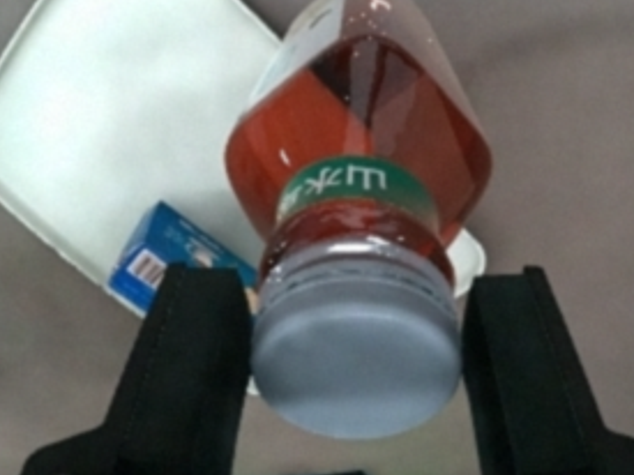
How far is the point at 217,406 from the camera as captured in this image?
84mm

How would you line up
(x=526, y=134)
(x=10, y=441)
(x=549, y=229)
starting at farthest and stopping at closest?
(x=10, y=441) → (x=549, y=229) → (x=526, y=134)

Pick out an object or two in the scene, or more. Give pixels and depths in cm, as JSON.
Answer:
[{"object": "beverage bottle", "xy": [360, 151], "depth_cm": 12.8}]

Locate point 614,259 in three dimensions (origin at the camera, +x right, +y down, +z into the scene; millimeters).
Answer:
(250, 24, 413)

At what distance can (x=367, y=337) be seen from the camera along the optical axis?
0.089m

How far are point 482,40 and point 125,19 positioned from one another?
23.4cm

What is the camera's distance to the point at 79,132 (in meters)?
0.375

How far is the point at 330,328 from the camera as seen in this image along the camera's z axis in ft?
0.290

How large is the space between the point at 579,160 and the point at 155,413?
0.366 metres

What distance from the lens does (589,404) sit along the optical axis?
0.075 meters

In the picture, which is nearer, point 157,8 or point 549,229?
point 157,8

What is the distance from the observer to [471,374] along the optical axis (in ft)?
0.306

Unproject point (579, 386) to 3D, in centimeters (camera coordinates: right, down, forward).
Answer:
(4.1, 2.5, 7.8)

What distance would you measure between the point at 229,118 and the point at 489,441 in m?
0.317

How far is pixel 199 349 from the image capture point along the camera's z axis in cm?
9.0

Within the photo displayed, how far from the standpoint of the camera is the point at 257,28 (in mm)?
322

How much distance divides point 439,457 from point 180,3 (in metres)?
0.539
